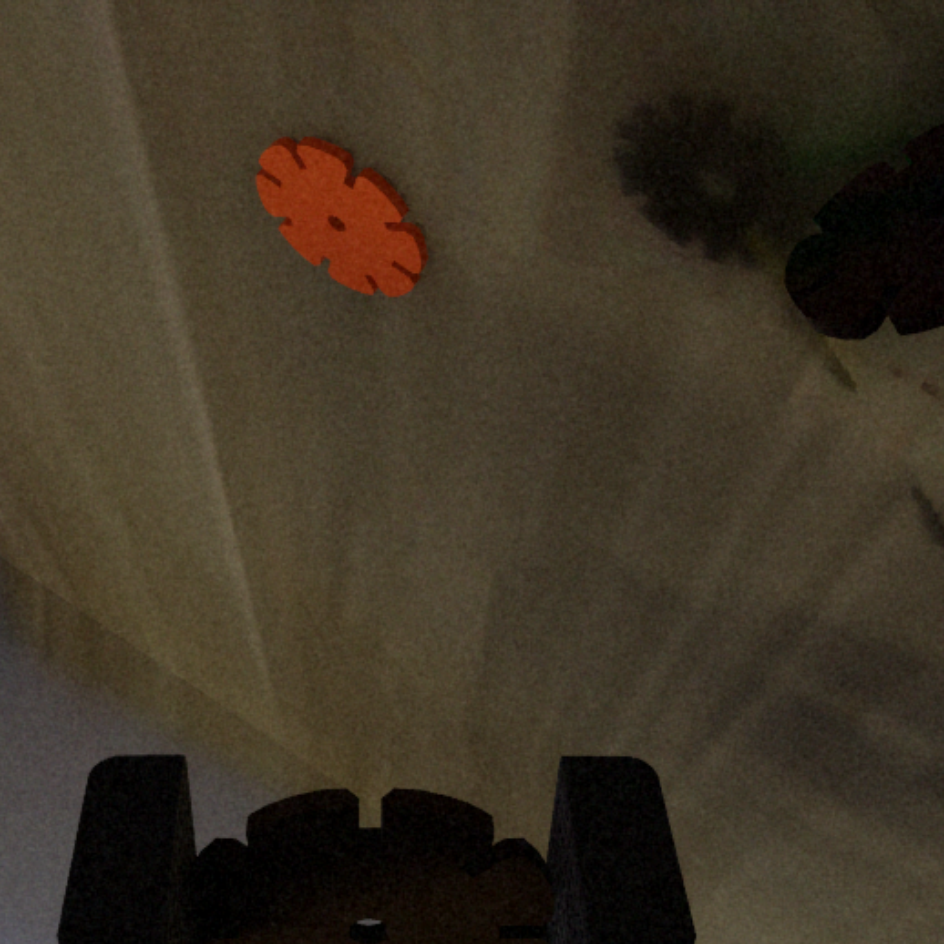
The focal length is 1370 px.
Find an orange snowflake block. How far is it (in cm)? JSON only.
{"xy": [310, 225], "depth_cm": 22.8}
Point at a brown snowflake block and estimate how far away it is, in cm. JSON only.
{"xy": [489, 895], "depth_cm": 11.4}
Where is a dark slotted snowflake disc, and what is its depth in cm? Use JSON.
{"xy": [881, 236], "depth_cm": 13.4}
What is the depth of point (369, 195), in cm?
21.1
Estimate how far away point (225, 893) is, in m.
0.114
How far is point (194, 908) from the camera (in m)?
0.115
